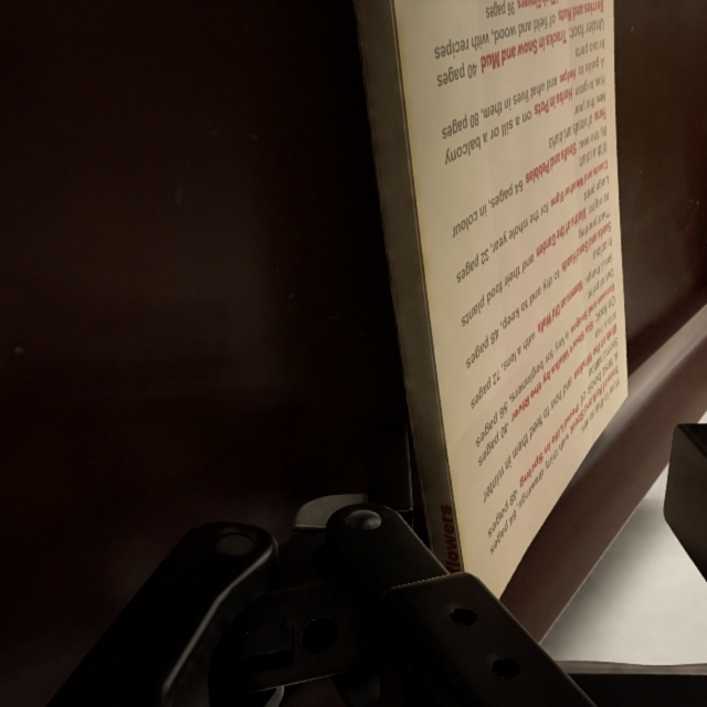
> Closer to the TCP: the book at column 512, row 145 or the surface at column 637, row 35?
Closer one's the book.
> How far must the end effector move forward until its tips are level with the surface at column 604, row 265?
That'd be 8.3 cm.
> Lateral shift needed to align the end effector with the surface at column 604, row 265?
I'd say 3.5 cm to the right.
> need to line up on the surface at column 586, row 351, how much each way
About 2.8 cm to the right and 0.1 cm up.
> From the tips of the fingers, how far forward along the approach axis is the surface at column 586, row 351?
Around 6.8 cm forward.
